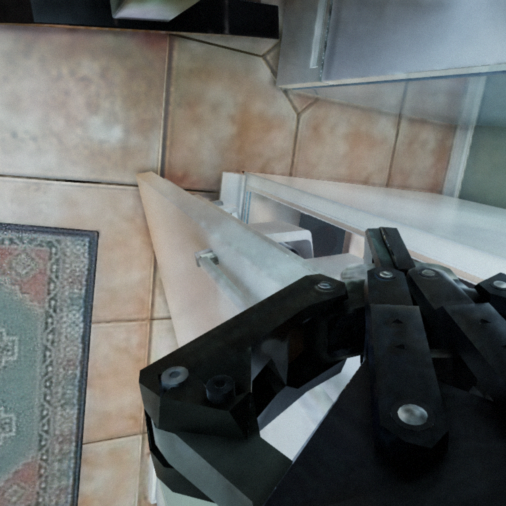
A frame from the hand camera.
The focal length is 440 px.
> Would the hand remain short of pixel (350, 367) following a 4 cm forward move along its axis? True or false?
True
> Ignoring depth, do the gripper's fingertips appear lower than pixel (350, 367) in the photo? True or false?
False
